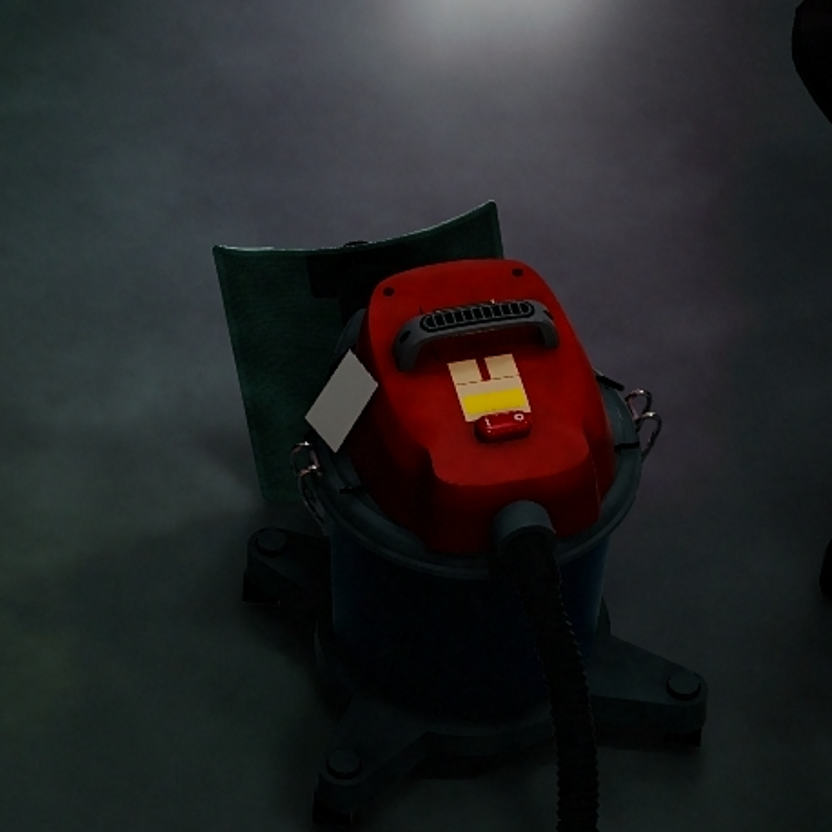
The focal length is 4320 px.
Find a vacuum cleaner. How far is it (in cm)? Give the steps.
Pixel: (406, 438)
Edge pixels: (409, 270), (495, 753)
Apparent span = √((495 − 409)² + (753 − 270)²) = 491 px
True span ≈ 45.1 cm
Distance from the camera = focal length × true span ÷ apparent span = 4320 × 45.1 ÷ 491 = 396.8 cm
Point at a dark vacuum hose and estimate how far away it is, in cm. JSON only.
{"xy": [578, 743], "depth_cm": 363.0}
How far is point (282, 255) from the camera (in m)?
3.915
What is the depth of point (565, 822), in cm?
363.9
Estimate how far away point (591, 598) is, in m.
3.883
